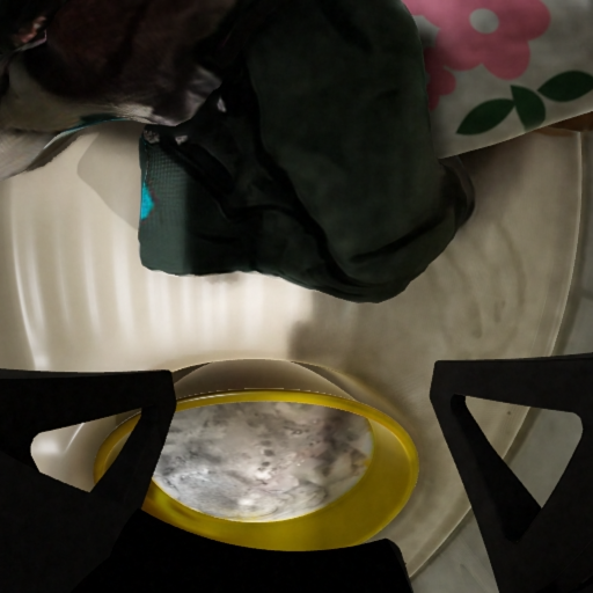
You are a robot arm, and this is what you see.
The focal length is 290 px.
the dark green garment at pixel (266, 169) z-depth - 11.5 cm.
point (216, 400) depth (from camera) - 17.7 cm.
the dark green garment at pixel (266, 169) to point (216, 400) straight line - 14.2 cm.
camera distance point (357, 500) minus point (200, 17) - 25.3 cm.
